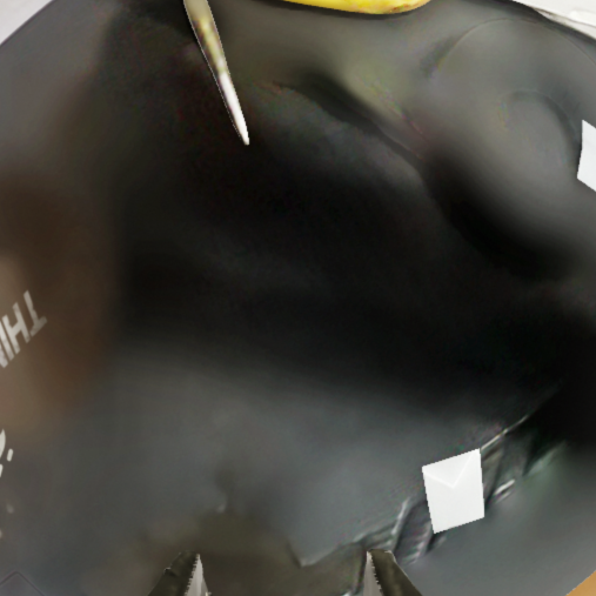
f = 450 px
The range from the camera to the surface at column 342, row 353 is 143 millimeters.
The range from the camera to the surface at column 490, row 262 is 147 millimeters.
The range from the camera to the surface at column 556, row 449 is 151 millimeters.
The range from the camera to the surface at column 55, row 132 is 134 millimeters.
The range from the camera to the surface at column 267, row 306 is 141 millimeters.
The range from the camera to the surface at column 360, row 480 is 145 millimeters.
